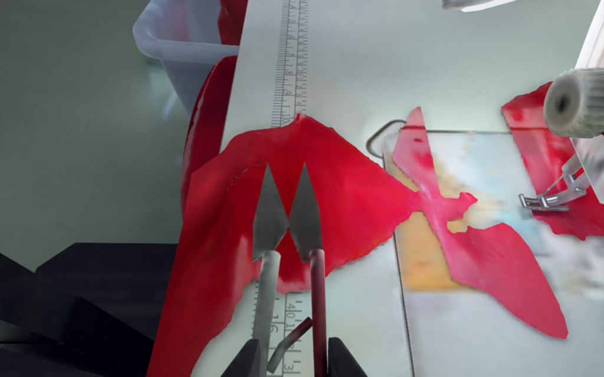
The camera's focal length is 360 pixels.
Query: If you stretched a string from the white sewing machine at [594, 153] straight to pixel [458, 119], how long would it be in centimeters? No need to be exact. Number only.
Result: 12
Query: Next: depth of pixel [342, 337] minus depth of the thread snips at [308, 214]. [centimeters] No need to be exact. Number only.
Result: 5
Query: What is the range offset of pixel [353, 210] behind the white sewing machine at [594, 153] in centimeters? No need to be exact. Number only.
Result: 7
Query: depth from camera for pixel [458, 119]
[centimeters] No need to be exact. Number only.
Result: 28
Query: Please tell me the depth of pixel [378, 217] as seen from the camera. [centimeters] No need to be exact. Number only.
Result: 22
